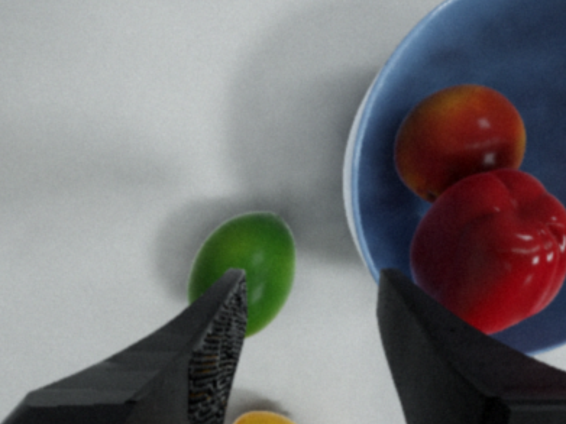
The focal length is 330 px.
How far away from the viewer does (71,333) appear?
0.25m

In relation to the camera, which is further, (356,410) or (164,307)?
(356,410)

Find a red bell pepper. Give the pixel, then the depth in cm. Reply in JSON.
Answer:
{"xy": [504, 243], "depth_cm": 13.4}

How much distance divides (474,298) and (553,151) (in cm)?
16.1

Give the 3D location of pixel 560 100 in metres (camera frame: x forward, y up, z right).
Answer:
(0.215, 0.076, 0.191)

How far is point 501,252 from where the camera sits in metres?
0.14

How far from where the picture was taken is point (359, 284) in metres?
0.27

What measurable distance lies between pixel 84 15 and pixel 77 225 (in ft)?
0.45

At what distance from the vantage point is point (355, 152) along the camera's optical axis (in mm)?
152

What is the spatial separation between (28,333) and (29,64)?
180mm

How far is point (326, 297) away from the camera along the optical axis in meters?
0.27

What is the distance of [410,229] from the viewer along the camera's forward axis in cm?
25.3

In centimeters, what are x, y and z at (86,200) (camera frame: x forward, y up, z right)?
(24.1, 0.7, -13.2)

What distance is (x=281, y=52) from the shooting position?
9.49 inches

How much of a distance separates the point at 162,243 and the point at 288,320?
0.11 m

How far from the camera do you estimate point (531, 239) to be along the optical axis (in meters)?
0.13

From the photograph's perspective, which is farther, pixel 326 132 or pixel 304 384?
pixel 304 384

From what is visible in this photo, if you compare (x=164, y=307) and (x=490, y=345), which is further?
(x=164, y=307)
